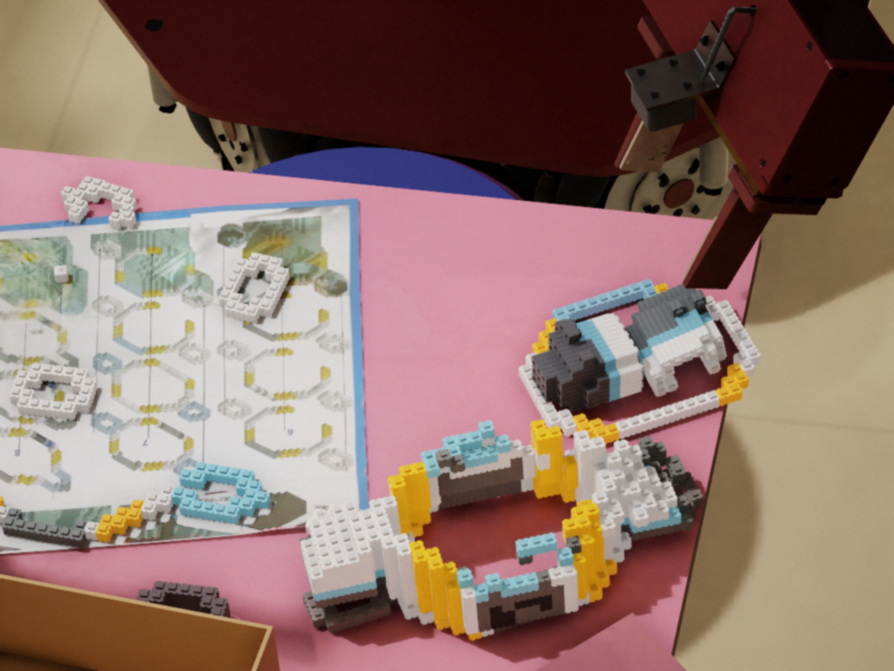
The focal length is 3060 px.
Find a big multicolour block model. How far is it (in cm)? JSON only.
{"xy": [389, 554], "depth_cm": 137.6}
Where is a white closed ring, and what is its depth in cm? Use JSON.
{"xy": [29, 404], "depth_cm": 149.3}
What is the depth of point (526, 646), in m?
1.39
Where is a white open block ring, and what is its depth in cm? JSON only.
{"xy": [124, 203], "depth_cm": 158.3}
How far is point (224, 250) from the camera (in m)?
1.56
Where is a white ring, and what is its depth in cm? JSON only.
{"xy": [229, 294], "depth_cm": 153.5}
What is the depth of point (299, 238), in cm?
156.7
